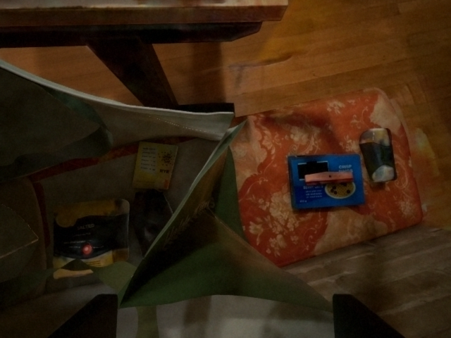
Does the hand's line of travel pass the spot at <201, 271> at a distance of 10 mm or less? nope
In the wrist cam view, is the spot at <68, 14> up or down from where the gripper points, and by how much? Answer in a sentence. In the wrist view, the vertical jog that puts the tool tip in line with the spot at <68, 14> is 295 mm up.
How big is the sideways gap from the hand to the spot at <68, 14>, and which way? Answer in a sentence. The side offset from the fingertips to the spot at <68, 14> works out to 219 mm left.
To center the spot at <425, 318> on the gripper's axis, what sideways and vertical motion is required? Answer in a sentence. To center the spot at <425, 318> on the tool axis, the gripper moves 309 mm right and 147 mm down.
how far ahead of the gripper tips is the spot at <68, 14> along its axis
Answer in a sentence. The remaining forward travel before the fingers are even with the spot at <68, 14> is 160 mm.
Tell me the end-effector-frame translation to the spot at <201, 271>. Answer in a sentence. Using the gripper's own axes, the move from the fingertips to the spot at <201, 271> is 21 mm left, 19 mm down and 83 mm forward.
